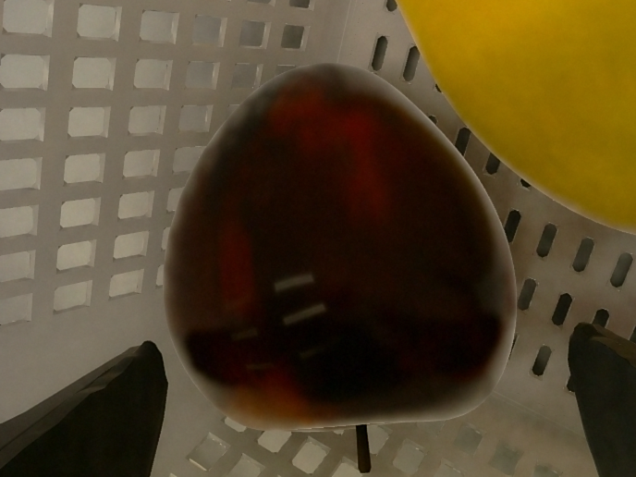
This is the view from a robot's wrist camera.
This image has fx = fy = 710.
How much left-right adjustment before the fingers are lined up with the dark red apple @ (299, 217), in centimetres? 1.1 left
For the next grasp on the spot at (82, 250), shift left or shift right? left
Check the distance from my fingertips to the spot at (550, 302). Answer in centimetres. 6.6
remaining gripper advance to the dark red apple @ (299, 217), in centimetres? 0.8
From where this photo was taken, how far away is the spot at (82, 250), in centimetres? 27.0
